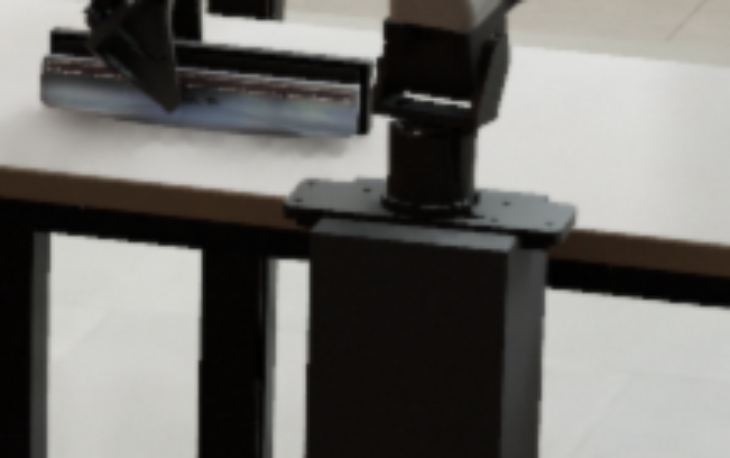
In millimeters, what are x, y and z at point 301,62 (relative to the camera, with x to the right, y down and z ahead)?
(-48, -125, 4495)

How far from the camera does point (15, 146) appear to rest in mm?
4449

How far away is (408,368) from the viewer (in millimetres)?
4142

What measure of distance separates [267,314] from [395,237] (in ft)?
2.934

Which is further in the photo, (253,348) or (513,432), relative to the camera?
(253,348)

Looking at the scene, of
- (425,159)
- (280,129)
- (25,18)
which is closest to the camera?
(425,159)

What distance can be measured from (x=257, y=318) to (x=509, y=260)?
92.4 cm

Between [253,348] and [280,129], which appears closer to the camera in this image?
[280,129]

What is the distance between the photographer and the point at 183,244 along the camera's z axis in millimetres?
4434

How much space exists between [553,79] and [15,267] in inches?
19.20

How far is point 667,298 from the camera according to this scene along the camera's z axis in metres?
4.343

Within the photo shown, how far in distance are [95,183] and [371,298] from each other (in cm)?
33.2

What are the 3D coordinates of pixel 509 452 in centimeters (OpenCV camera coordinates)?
(10.1, 15.7, 417.8)

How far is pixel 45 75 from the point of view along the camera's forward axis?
4.526 m

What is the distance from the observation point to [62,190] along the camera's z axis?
172.97 inches

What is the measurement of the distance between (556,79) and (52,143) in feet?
1.443

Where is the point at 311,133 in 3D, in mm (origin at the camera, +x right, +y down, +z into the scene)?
(-40, -72, 4479)

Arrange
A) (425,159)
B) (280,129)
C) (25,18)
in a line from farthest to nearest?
(25,18) > (280,129) > (425,159)

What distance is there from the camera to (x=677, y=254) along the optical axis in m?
4.278

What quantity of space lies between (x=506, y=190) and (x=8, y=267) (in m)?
0.612

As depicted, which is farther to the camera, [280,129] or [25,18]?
[25,18]

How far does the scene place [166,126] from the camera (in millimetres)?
4506

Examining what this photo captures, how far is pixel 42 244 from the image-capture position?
15.918ft
